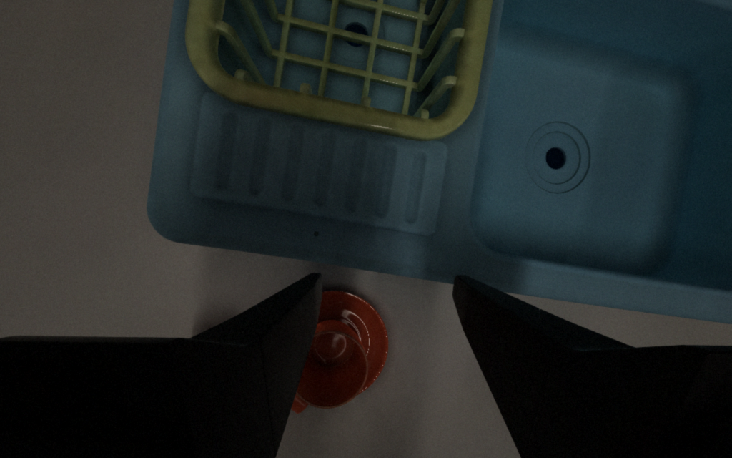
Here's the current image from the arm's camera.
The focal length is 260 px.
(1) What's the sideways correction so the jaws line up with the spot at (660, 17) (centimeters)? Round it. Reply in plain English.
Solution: To line the gripper up with the spot at (660, 17), it needs to move 18 cm to the right.
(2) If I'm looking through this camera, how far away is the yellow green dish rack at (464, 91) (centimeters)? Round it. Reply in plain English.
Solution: The z-distance from the camera to the yellow green dish rack at (464, 91) is 13 cm.
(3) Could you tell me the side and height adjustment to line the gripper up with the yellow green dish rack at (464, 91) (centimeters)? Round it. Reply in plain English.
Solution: To aim the arm at the yellow green dish rack at (464, 91), jog it 4 cm to the right and 8 cm up.
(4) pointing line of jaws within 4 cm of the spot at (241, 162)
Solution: No.
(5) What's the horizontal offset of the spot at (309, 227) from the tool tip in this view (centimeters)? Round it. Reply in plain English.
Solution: The sideways correction needed to align the end effector with the spot at (309, 227) is 4 cm to the left.
